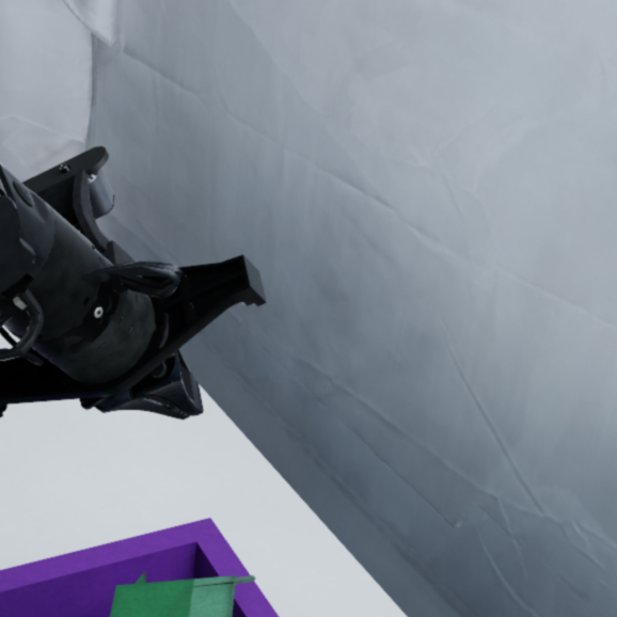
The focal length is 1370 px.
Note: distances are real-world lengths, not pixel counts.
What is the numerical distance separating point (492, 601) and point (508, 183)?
44.9 cm

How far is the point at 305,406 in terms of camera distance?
1634 mm

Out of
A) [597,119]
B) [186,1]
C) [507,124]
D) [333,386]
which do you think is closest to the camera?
[597,119]

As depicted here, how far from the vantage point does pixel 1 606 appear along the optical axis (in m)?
0.969

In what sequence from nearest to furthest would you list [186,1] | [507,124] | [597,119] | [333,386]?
[597,119] < [507,124] < [333,386] < [186,1]

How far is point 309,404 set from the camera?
5.338 ft

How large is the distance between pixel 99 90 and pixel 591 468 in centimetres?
99.1

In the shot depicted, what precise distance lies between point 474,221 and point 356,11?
255 millimetres

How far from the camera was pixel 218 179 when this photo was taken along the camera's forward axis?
1.702 metres

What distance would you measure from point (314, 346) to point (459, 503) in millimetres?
269

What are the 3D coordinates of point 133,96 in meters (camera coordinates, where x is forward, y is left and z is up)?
(1.855, 0.236, 0.287)

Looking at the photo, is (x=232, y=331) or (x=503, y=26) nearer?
(x=503, y=26)

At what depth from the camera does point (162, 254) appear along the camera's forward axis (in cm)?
187.7

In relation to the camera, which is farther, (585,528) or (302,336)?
(302,336)

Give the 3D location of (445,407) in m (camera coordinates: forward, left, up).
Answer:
(1.416, -0.141, -0.102)

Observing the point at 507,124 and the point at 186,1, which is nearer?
the point at 507,124

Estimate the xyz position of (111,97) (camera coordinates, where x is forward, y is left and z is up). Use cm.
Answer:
(191.6, 27.5, 29.5)

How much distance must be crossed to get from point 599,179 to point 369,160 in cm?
31.2

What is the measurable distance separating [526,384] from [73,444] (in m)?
0.430

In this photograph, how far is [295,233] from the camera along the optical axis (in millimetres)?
1575

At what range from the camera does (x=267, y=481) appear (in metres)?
1.231

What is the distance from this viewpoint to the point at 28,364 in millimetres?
710

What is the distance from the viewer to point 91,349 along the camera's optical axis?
65.8 centimetres
